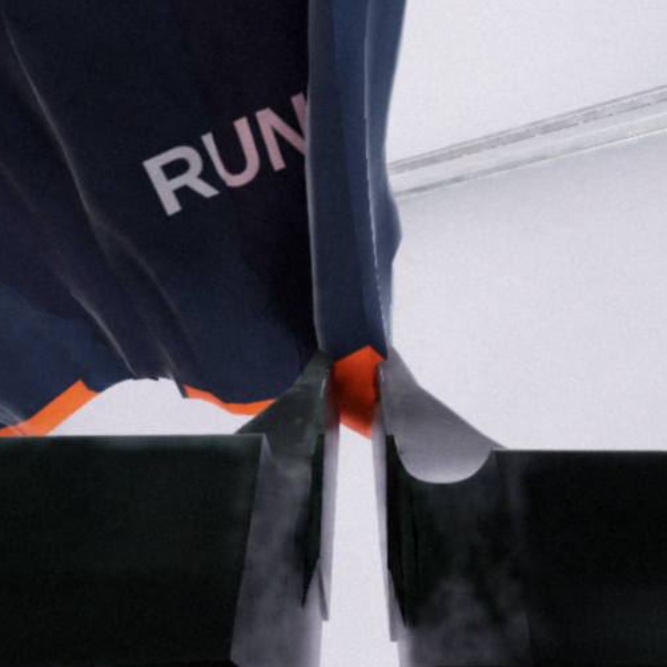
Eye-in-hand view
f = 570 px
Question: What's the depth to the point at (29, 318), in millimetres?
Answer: 236

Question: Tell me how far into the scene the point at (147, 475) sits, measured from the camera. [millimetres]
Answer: 33

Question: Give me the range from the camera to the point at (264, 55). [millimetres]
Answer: 153

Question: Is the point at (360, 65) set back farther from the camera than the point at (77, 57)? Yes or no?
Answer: No

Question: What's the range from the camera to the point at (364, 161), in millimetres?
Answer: 124

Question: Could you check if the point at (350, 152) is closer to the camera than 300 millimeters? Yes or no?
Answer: Yes

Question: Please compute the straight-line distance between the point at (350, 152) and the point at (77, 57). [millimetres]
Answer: 81

